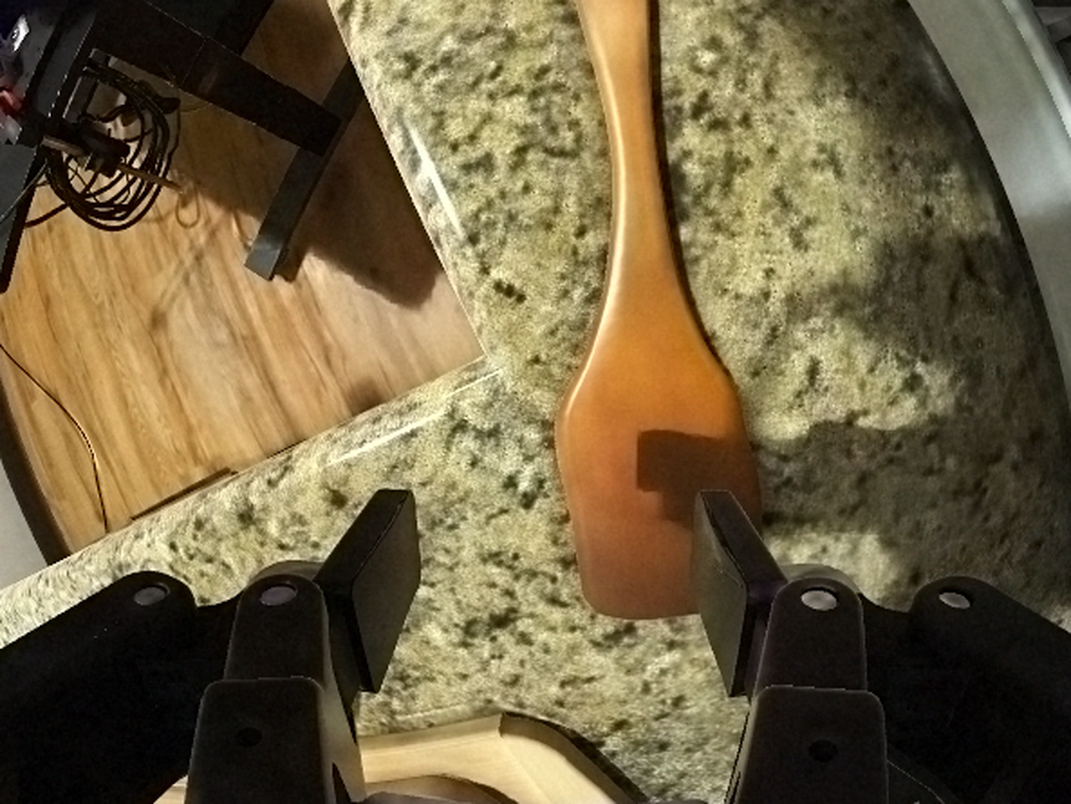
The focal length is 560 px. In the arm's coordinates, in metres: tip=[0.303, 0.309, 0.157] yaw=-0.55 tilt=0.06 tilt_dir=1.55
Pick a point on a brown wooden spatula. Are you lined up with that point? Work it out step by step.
Brown wooden spatula: pixel (643, 427)
Where the gripper would land: (567, 429)
Error right in the image ≈ 0.026 m
Error up in the image ≈ 0.001 m
Image right, in the arm's axes = (cos(yaw), sin(yaw)) = (cos(-0.55), sin(-0.55)) = (0.853, -0.523)
Image up, in the arm's axes = (-sin(yaw), cos(yaw)) = (0.523, 0.853)
Move = error right × image right + error up × image up = 0.026 × (0.853, -0.523) + 0.001 × (0.523, 0.853) = (0.023, -0.013) m
Target = tip + move = (0.303, 0.309) + (0.023, -0.013) = (0.326, 0.296) m
Distance to move = √(0.023² + (-0.013)²) = 0.026 m
Lined up (within 0.02 m)? 0.026 ≥ 0.02, so no
